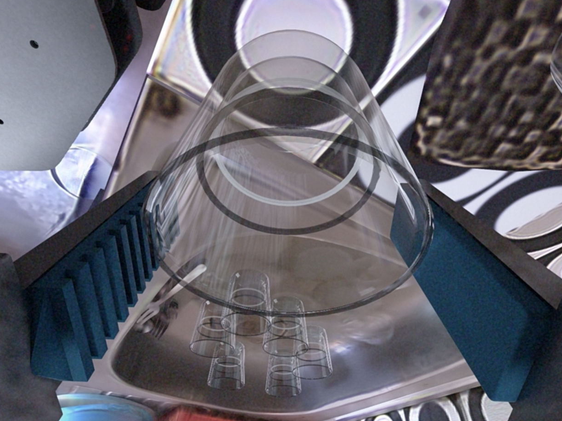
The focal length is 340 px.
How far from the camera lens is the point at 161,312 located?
0.466 metres

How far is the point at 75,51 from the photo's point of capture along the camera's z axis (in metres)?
0.532

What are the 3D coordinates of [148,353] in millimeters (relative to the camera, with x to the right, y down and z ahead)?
(-212, 229, 536)

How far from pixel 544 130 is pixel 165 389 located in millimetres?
582

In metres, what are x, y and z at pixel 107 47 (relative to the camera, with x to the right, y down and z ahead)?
(-0.274, -0.258, 0.528)

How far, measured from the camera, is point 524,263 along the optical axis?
0.049 metres

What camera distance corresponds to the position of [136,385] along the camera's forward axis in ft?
1.663

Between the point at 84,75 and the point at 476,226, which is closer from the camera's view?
the point at 476,226

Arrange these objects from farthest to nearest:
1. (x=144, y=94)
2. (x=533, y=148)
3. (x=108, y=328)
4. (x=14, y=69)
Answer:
1. (x=14, y=69)
2. (x=533, y=148)
3. (x=144, y=94)
4. (x=108, y=328)

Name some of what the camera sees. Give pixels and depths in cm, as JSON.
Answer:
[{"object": "bright steel fork", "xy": [155, 310], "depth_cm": 45.0}]

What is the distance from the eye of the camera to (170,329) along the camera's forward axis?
0.523 m

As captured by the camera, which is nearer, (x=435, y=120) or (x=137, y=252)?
(x=137, y=252)

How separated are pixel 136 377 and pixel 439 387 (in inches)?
17.57

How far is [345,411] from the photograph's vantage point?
58.3cm

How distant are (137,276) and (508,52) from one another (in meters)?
0.173

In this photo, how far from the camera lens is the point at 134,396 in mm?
543

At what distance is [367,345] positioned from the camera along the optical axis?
0.535 m

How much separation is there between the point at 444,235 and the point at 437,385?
20.55 inches
